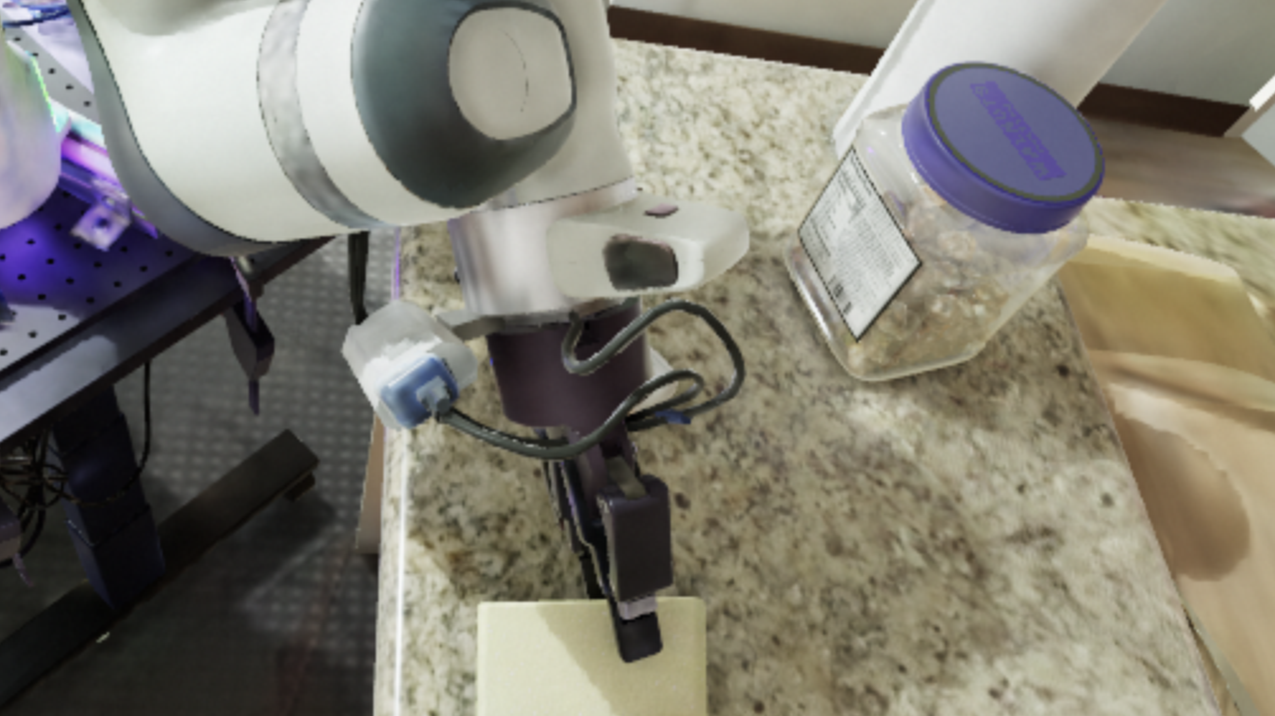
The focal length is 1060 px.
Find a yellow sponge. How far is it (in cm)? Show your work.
Pixel: (549, 699)
Endpoints: (477, 674), (705, 667)
Apparent size = sqrt((705 - 477)^2 + (674 - 667)^2) = 228 px
True size ≈ 11.7 cm
Distance from the camera = focal length * true size / apparent size = 1060 * 11.7 / 228 = 54.4 cm
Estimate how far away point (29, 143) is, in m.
0.80
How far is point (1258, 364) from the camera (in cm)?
94.3
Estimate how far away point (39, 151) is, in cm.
81.3
